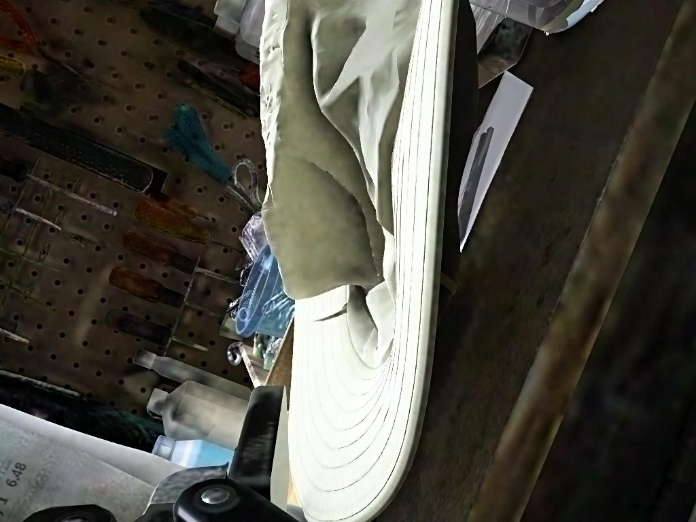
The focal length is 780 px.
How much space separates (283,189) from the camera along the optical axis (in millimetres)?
322

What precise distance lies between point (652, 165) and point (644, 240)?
0.098 ft

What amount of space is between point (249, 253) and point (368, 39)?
1.339 feet

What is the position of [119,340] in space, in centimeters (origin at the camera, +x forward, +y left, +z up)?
(85.3, 25.0, -8.7)

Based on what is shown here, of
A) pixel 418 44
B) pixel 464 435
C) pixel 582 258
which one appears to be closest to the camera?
pixel 418 44

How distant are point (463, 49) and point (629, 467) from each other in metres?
0.17

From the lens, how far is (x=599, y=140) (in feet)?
0.97

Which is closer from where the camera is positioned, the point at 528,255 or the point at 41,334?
the point at 528,255

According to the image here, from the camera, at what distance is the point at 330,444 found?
0.36 m

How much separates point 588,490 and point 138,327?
0.60 meters

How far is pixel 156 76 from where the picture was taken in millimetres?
836

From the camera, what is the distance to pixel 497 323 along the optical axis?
1.040 feet

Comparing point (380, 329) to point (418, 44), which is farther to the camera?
point (380, 329)

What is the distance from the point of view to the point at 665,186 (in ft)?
0.96

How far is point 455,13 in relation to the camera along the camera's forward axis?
0.20 metres

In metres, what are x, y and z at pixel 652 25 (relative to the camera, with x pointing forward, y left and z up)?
(0.291, -0.114, 0.088)

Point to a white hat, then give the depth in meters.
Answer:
[370, 162], 0.294 meters

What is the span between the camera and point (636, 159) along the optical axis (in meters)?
0.28
